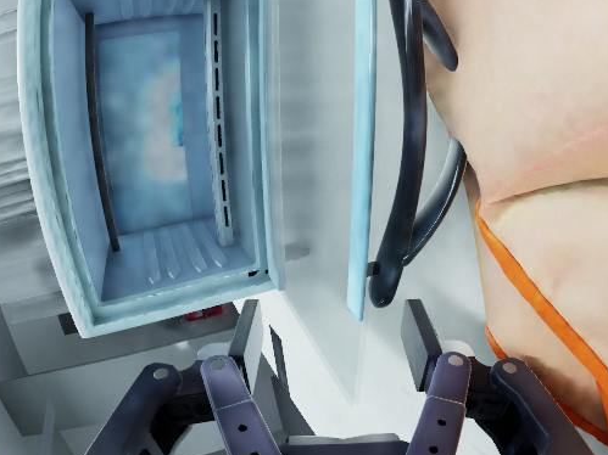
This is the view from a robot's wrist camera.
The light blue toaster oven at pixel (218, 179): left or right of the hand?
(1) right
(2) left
(2) left
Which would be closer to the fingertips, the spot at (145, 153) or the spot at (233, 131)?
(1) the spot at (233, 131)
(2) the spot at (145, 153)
(1) the spot at (233, 131)
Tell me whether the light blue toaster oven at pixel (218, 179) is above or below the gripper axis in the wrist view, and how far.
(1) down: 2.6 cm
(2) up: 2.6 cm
(2) up: 2.6 cm
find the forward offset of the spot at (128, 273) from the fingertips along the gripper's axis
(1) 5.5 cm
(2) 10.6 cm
(2) 10.6 cm
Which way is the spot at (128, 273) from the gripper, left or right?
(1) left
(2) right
(1) left
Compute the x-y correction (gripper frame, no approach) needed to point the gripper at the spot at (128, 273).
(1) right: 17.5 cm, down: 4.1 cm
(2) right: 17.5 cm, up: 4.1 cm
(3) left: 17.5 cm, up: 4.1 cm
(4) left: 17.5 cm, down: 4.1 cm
(4) left: 17.5 cm, down: 4.1 cm
